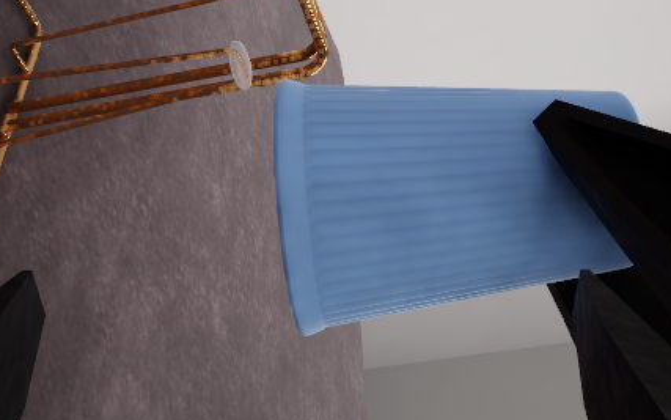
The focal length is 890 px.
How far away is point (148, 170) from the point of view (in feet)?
2.021

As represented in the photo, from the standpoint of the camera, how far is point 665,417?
10.9 centimetres

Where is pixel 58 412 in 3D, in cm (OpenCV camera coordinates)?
(-14.0, 10.3, 46.0)

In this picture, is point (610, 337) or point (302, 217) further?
point (302, 217)

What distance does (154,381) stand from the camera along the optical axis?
573 millimetres

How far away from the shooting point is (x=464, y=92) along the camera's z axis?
0.263 meters

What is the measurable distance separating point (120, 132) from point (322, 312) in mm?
361

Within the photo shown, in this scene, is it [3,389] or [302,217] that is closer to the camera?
[3,389]

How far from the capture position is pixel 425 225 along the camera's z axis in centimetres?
24.4

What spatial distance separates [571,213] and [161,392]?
1.298ft

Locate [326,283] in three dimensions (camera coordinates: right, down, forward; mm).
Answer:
(-3, 21, 249)

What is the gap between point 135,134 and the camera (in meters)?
0.605

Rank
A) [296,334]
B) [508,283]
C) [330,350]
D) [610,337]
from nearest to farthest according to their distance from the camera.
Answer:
1. [610,337]
2. [508,283]
3. [296,334]
4. [330,350]

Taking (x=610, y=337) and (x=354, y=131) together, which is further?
(x=354, y=131)

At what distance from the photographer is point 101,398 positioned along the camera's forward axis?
50.4cm

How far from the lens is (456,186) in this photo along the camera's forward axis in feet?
0.798

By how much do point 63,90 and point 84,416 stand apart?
18.3 cm

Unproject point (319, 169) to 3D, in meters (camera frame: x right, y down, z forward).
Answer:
(-0.004, -0.011, 0.243)

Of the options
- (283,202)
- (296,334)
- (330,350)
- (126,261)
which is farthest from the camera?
(330,350)

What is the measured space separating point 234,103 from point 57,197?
14.06 inches

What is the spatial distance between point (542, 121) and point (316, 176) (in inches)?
2.59

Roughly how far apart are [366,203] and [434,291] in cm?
3.6

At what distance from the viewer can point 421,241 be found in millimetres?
245
